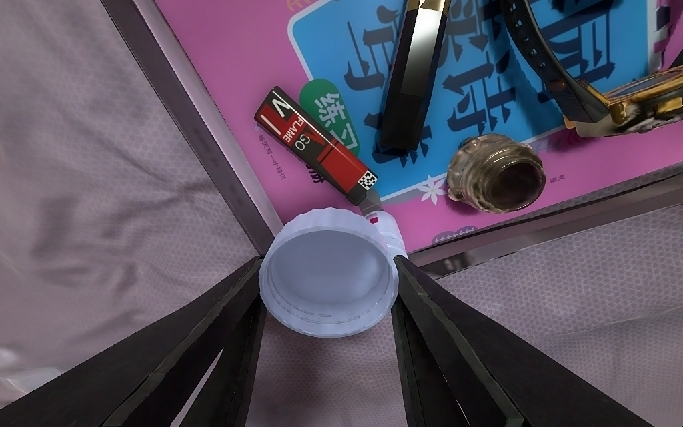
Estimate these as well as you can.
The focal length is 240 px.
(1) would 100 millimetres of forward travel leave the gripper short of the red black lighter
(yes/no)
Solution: No
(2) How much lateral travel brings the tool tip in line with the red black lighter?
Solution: Left 13 millimetres
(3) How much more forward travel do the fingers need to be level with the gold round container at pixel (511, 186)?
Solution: About 55 millimetres
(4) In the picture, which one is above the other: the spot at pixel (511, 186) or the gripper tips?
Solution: The spot at pixel (511, 186)
